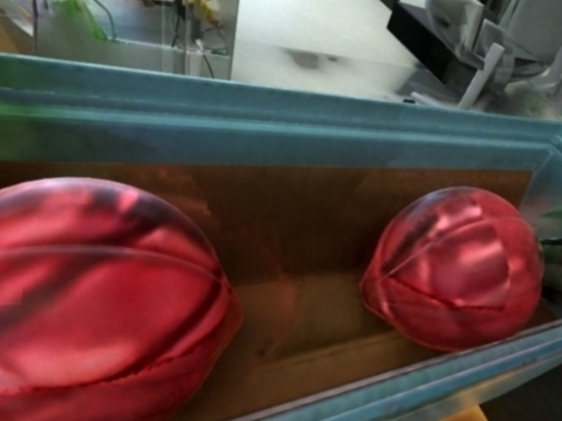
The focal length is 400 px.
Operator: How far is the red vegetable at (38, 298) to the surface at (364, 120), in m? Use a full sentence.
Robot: The surface at (364, 120) lies at a distance from the red vegetable at (38, 298) of about 0.109 m.
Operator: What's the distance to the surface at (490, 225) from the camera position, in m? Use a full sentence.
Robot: The surface at (490, 225) has a depth from the camera of 0.101 m.
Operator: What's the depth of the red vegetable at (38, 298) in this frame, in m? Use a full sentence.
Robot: Relative to the camera, the red vegetable at (38, 298) sits at a depth of 0.064 m.
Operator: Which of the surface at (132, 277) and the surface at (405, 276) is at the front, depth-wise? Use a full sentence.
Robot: The nearer to the camera, of the surface at (132, 277) and the surface at (405, 276), is the surface at (132, 277).
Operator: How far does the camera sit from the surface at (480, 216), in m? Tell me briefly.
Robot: The surface at (480, 216) sits 0.105 m from the camera.
